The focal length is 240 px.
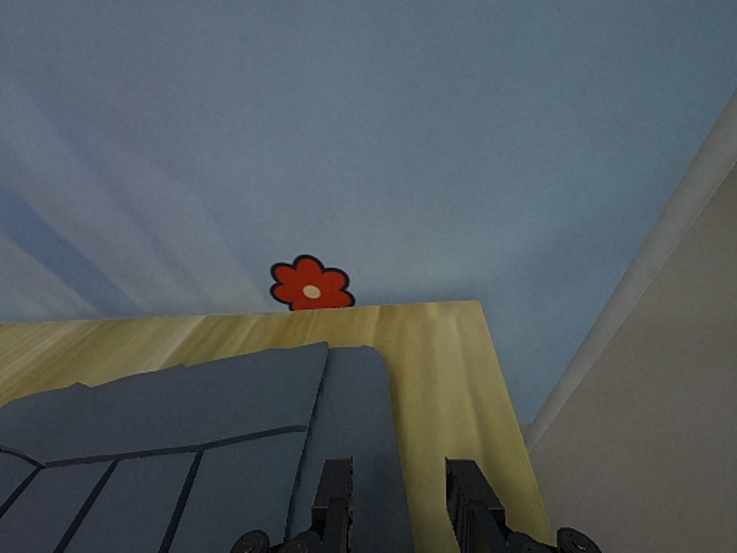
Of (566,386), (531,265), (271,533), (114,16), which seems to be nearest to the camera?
(271,533)

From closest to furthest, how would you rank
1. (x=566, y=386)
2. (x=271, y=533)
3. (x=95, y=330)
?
1. (x=271, y=533)
2. (x=95, y=330)
3. (x=566, y=386)

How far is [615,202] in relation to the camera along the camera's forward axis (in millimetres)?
142

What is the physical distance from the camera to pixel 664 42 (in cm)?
10.1

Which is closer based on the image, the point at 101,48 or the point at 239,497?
the point at 239,497

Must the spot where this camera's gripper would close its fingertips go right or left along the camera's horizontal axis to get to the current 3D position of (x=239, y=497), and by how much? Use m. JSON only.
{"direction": "left", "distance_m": 0.062}

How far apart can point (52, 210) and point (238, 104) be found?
0.177m

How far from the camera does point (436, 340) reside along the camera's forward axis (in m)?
0.161

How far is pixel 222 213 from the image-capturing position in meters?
0.173

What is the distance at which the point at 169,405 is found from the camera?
132 millimetres

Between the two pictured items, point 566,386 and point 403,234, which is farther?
point 566,386

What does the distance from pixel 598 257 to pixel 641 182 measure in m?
0.050

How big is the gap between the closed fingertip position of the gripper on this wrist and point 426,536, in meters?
0.041

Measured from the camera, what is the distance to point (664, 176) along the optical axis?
0.429 feet

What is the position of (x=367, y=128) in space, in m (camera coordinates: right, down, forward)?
(0.000, -0.081, 0.131)

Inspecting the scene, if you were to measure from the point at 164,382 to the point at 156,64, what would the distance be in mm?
176

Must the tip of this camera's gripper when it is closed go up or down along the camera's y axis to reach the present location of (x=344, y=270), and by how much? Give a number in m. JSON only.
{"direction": "up", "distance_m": 0.071}

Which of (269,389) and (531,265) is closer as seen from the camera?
(269,389)

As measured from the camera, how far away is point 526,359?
9.54 inches

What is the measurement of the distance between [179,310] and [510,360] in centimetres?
34.0

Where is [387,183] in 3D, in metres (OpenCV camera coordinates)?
(0.012, -0.058, 0.148)

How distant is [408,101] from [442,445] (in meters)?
0.172

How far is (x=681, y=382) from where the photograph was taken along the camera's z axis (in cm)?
75.0

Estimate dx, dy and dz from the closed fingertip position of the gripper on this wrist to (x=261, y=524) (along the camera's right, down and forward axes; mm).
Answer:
(-50, 27, 11)

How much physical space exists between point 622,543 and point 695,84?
2.966ft

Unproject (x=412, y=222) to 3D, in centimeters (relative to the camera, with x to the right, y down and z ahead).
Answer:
(3.0, -3.7, 16.2)

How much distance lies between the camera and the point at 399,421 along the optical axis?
0.413ft
